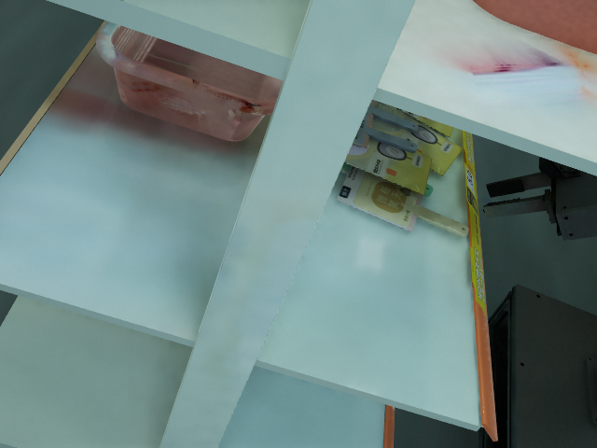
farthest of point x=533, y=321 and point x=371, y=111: point x=533, y=321
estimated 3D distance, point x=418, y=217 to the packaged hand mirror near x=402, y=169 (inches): 3.3
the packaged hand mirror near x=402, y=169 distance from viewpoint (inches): 42.7
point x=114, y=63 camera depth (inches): 37.4
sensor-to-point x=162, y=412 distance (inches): 42.8
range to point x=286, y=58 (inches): 21.6
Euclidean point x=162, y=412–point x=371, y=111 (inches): 22.8
